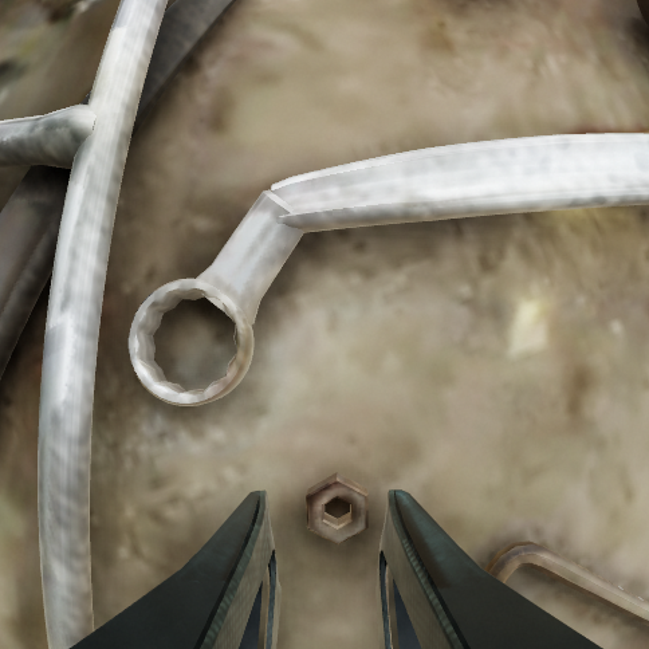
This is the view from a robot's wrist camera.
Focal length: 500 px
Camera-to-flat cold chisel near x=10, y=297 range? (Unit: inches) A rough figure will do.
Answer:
4 inches.
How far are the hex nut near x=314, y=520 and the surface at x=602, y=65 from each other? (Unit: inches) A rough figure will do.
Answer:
That's roughly 6 inches.
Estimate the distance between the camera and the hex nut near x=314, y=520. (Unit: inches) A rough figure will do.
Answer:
Roughly 4 inches.
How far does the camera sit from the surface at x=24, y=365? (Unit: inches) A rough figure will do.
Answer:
Close to 4 inches.
